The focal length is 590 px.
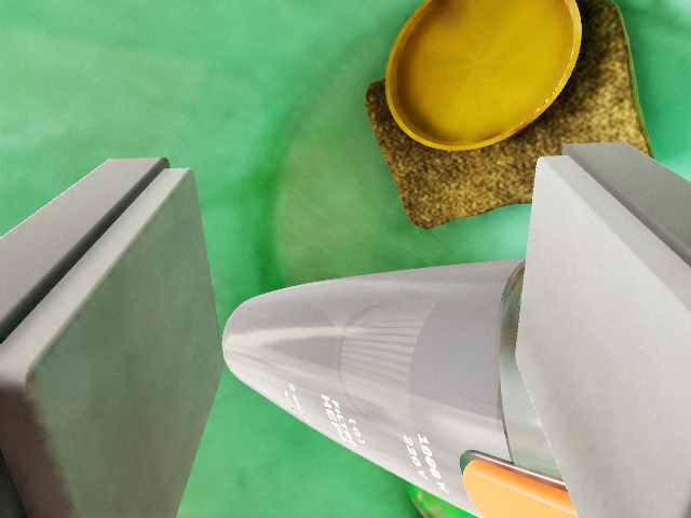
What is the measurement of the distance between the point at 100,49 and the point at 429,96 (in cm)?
12.7

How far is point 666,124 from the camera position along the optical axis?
0.810ft

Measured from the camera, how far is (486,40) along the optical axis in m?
0.232

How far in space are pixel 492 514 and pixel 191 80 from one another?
19.5 centimetres

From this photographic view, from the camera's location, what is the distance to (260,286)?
0.362 meters

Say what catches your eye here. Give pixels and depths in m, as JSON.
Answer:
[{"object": "round lid", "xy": [482, 75], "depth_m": 0.236}]

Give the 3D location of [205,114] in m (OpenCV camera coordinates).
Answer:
(-0.063, -0.065, 0.266)

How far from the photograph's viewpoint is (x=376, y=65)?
286 millimetres

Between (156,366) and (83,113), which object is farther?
(83,113)

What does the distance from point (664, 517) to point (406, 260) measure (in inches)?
11.29

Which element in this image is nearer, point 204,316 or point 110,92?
point 204,316

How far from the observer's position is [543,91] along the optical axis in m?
0.228

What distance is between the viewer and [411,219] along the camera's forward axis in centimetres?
27.6

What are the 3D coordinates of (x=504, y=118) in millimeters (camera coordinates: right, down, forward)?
(64, -57, 237)

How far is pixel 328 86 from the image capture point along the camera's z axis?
29.9cm

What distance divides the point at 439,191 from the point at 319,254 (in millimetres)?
102

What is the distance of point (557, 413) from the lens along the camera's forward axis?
0.190 ft

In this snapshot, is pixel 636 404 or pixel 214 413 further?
pixel 214 413
